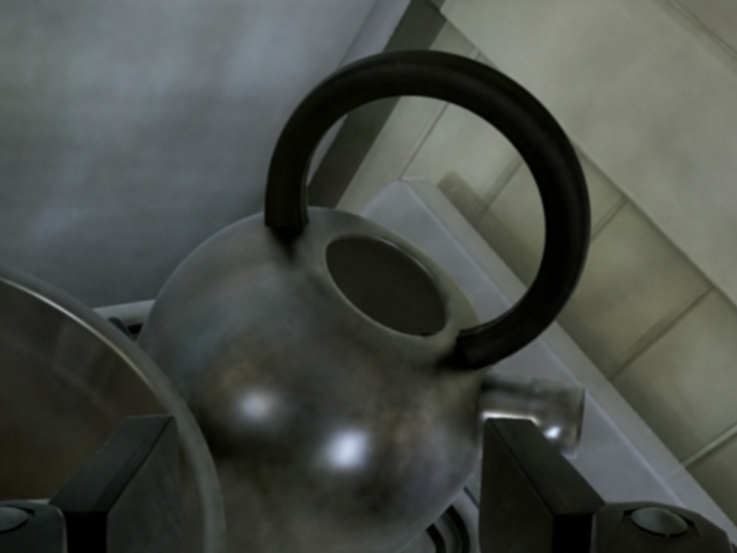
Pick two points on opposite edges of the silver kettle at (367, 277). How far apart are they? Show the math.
Real size ≈ 18.9 cm
Opposite edges: (298, 103), (455, 498)
Size in pixels = sqrt((455 - 298)^2 + (498 - 103)^2) = 425 px
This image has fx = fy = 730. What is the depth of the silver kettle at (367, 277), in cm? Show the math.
Distance from the camera = focal length * real size / size in pixels = 730 * 18.9 / 425 = 32.5 cm
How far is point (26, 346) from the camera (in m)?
0.28
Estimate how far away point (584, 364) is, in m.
0.48
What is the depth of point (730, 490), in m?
0.50
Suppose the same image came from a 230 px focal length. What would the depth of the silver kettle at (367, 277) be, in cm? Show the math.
Distance from the camera = focal length * real size / size in pixels = 230 * 18.9 / 425 = 10.2 cm
